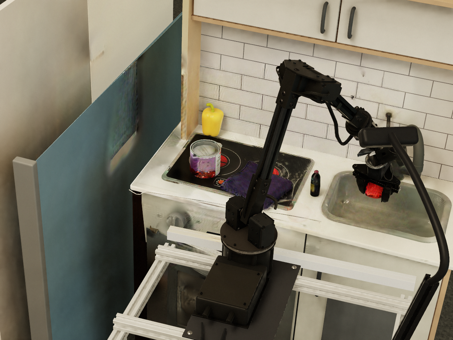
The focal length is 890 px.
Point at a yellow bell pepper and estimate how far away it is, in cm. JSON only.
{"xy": [210, 124], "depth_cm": 193.0}
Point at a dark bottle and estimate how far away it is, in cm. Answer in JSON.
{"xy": [314, 177], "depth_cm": 176.3}
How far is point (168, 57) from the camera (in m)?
2.23
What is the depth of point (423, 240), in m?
1.68
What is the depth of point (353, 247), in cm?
169.4
